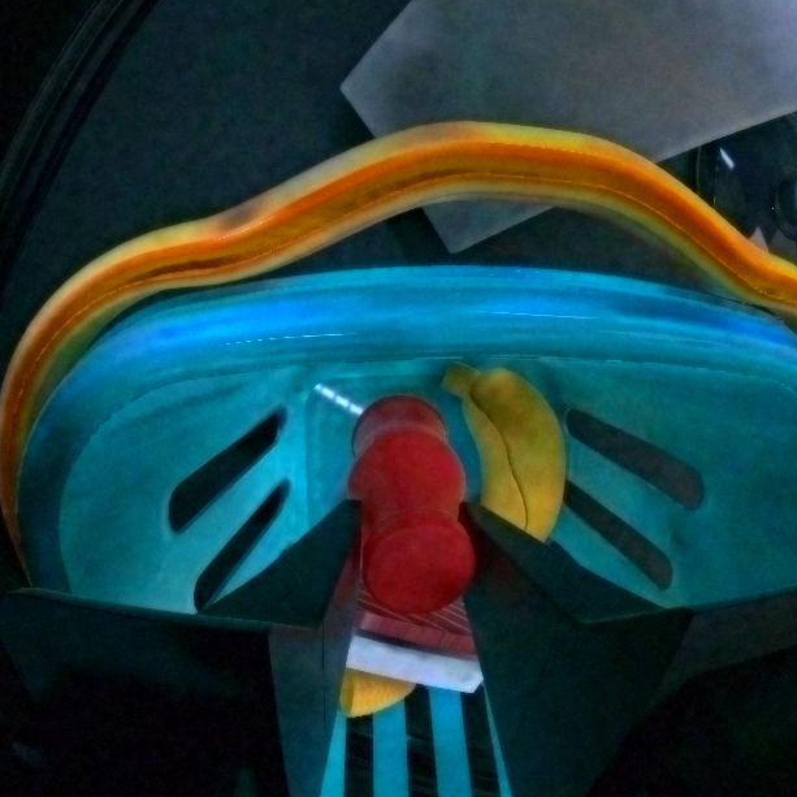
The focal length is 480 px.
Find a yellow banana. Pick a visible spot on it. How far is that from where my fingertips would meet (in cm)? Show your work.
Where the fingertips would meet: pixel (401, 522), depth ~ 10.9 cm
Yellow banana: pixel (506, 416), depth ~ 16.5 cm
Forward = object depth - fingertip depth = 16.5 - 10.9 = 5.6 cm
Right of the fingertips ~ 4.3 cm
Down from the fingertips ~ -2.5 cm
Distance = sqrt(forward**2 + right**2 + down**2) = sqrt(5.6**2 + 4.3**2 + (-2.5)**2) = 7.5 cm
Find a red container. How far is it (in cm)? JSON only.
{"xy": [391, 468], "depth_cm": 10.4}
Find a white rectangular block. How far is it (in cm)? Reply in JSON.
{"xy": [450, 676], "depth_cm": 20.2}
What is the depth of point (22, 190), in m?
0.15
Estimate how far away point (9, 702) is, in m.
0.27
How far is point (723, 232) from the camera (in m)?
0.06
